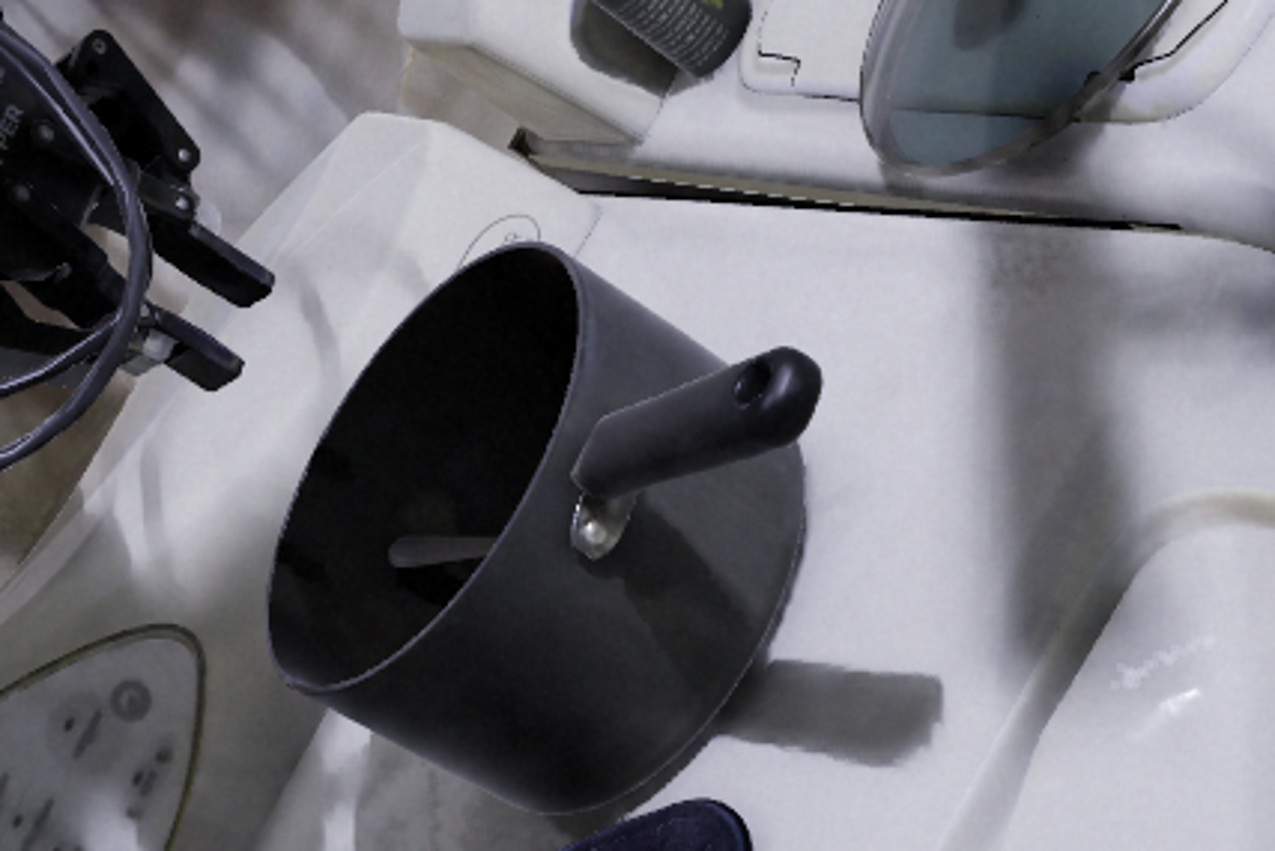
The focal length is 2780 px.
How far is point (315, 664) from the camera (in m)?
1.046
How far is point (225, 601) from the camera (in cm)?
124.7
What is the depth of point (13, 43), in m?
0.783
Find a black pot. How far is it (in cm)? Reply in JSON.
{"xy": [658, 625], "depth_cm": 95.0}
